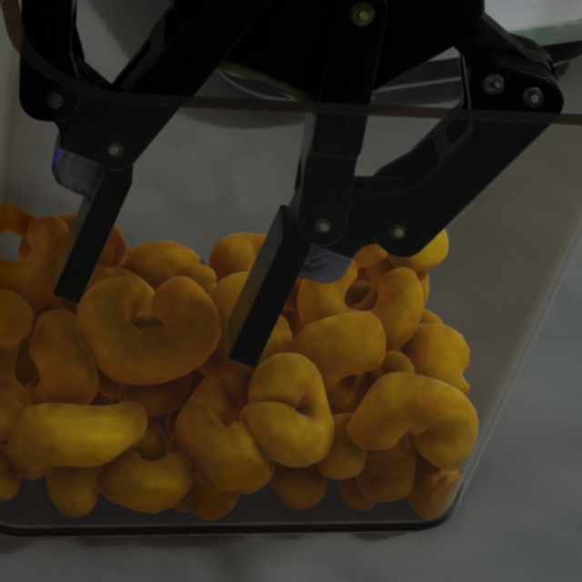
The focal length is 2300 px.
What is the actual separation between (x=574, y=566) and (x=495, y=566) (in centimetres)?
2.4

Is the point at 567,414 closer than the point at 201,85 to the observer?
No

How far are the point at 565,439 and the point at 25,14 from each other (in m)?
0.230

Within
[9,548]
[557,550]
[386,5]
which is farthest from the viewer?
[557,550]

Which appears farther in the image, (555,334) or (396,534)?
(555,334)

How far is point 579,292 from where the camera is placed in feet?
2.418

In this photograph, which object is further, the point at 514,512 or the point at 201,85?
the point at 514,512

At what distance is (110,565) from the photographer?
60.6cm

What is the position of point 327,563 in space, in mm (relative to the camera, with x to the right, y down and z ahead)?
(10, 74, 624)

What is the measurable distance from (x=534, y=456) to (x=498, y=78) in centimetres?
16.0

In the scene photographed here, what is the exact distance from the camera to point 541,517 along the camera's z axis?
0.656 meters

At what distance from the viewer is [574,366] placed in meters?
0.709

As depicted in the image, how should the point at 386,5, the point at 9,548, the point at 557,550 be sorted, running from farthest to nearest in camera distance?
the point at 557,550
the point at 9,548
the point at 386,5

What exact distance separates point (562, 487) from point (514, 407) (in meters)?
0.033

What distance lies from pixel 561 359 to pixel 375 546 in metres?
0.110

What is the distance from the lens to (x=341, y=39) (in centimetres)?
54.1

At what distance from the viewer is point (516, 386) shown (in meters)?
0.696

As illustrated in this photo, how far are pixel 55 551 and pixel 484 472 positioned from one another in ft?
0.436

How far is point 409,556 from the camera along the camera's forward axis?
63.3 cm

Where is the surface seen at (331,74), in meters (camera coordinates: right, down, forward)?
(0.010, -0.051, 0.545)

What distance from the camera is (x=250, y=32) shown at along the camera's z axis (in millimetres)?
546

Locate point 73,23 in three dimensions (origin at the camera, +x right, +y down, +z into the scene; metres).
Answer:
(-0.054, -0.066, 0.566)

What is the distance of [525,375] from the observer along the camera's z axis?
70.1 cm
